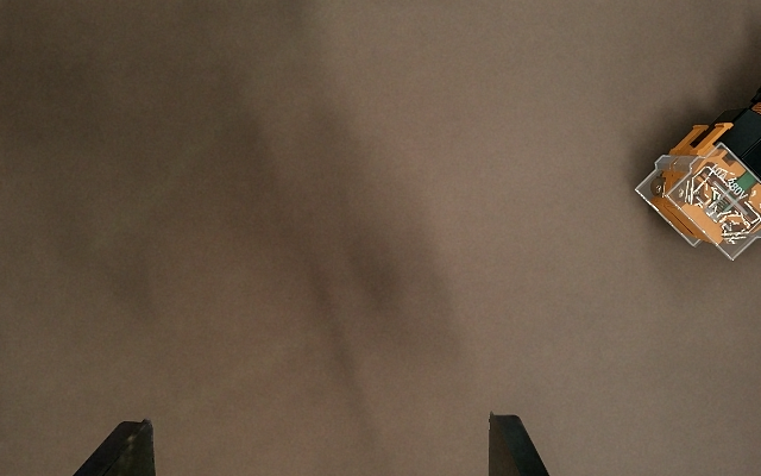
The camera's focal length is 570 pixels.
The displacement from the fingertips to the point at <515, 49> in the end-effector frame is sixty-four millimetres right, one hundred fifteen millimetres up and sixty-seven millimetres forward.
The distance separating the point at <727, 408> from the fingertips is one hundred fifty-nine millimetres.
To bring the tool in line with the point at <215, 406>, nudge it left.
